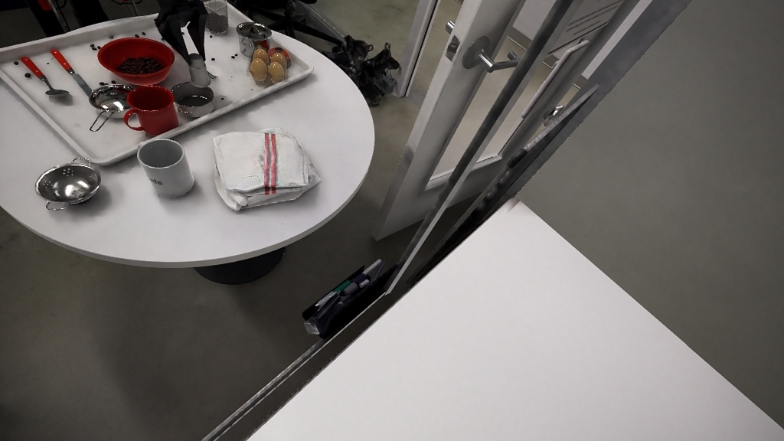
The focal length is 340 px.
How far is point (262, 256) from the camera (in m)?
1.460
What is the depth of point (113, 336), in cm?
118.6
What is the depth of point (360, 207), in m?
1.755
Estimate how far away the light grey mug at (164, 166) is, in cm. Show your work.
True size: about 12.2 cm
Edge pixels: (155, 139), (175, 196)
Size in pixels = sqrt((175 - 155)^2 + (196 - 139)^2) = 60 px
Distance = focal length * true size / size in pixels = 340 * 12.2 / 60 = 69.1 cm
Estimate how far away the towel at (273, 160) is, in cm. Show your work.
True size: about 18.3 cm
Edge pixels: (222, 166), (305, 158)
Size in pixels = sqrt((305 - 222)^2 + (166 - 158)^2) = 83 px
Distance = focal length * true size / size in pixels = 340 * 18.3 / 83 = 75.0 cm
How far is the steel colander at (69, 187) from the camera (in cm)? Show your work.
True size: about 8.7 cm
Edge pixels: (60, 164), (76, 205)
Size in pixels = sqrt((76 - 60)^2 + (205 - 164)^2) = 44 px
Distance = focal length * true size / size in pixels = 340 * 8.7 / 44 = 67.2 cm
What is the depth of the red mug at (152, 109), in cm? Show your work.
True size: about 11.3 cm
Edge pixels: (149, 133), (157, 85)
Size in pixels = sqrt((157 - 149)^2 + (133 - 85)^2) = 49 px
Distance = focal length * true size / size in pixels = 340 * 11.3 / 49 = 78.4 cm
